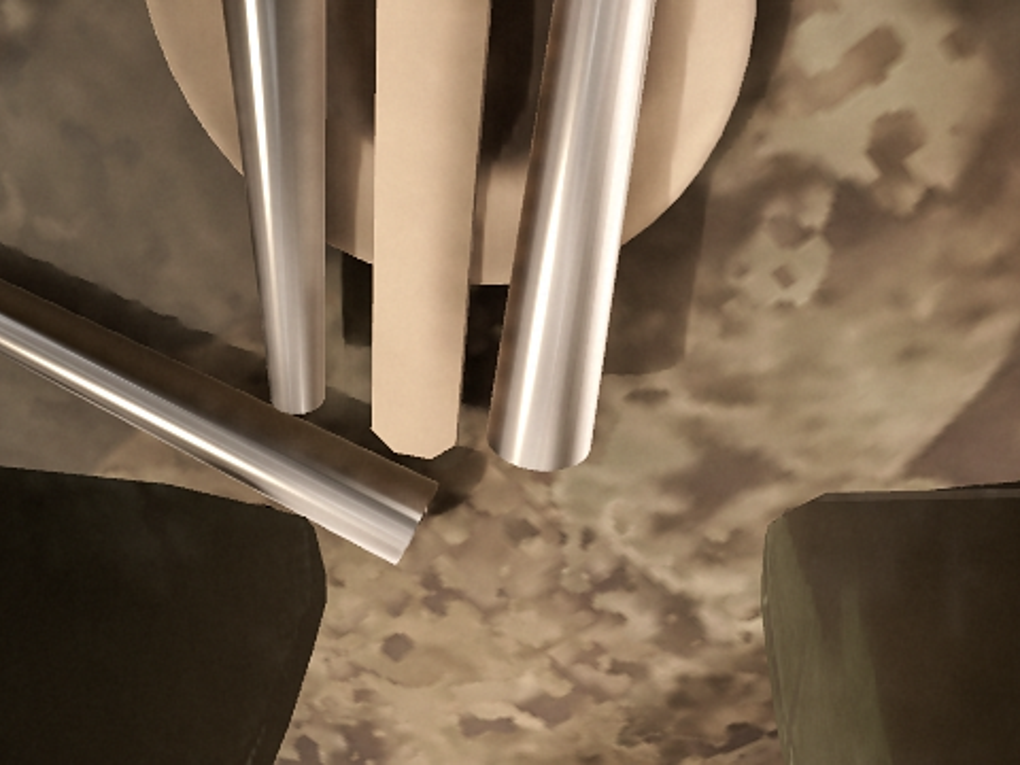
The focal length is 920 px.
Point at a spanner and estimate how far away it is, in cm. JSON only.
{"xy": [440, 122], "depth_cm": 15.8}
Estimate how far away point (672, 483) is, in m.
0.213
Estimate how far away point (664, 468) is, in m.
0.211
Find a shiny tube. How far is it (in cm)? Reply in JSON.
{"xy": [606, 58], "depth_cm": 13.9}
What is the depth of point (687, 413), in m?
0.203
